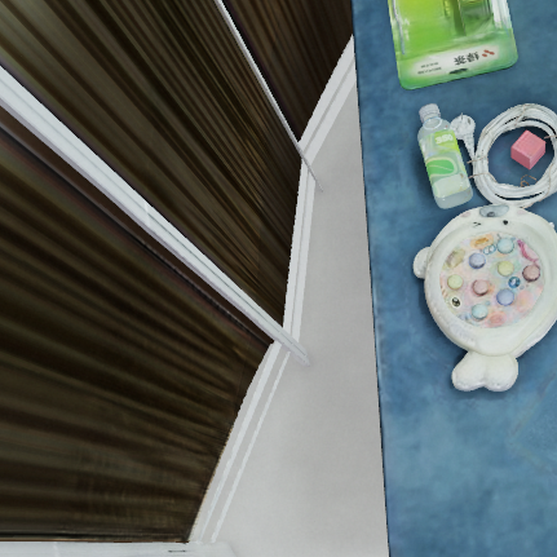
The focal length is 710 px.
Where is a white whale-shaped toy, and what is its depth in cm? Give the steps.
Position in the image: (468, 265)
Edges: (421, 250), (546, 333)
Size in pixels = sqrt((546 - 421)^2 + (333 - 250)^2) = 150 px
Physical size: about 22.1 cm
Depth = focal length * physical size / size in pixels = 710 * 22.1 / 150 = 104.6 cm
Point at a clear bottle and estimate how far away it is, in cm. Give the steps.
Position in the image: (442, 140)
Edges: (428, 113), (456, 205)
Size in pixels = sqrt((456 - 428)^2 + (205 - 113)^2) = 96 px
Physical size: about 15.4 cm
Depth = focal length * physical size / size in pixels = 710 * 15.4 / 96 = 113.9 cm
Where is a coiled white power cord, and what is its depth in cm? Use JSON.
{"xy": [489, 191], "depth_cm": 107.9}
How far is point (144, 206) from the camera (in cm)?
105.7
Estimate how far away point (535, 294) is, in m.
0.99
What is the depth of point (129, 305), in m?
1.12
